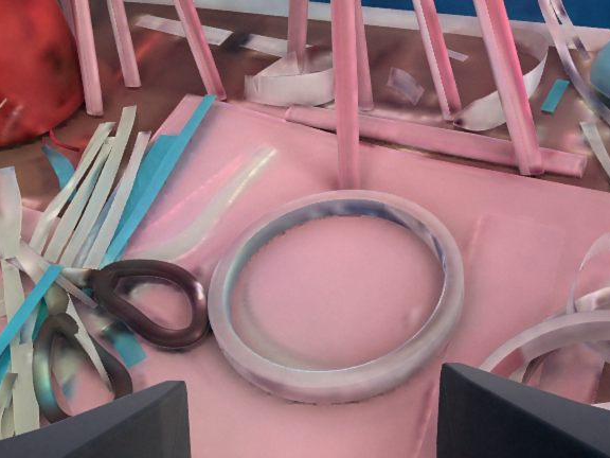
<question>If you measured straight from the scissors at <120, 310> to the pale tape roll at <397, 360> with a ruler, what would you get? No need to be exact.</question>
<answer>4 in or so.</answer>
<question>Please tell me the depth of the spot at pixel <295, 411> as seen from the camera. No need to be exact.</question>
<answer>About 10 in from the camera.</answer>
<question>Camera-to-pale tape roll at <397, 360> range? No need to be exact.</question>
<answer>The pale tape roll at <397, 360> sits about 9 in away.</answer>
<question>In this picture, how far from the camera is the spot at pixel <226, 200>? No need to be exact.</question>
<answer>That's 12 in.</answer>
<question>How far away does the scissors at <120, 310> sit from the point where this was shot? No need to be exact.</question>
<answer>11 in, roughly.</answer>
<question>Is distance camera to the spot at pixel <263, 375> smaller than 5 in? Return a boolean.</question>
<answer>False</answer>
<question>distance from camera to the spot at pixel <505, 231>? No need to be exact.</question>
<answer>The depth is 11 in.</answer>
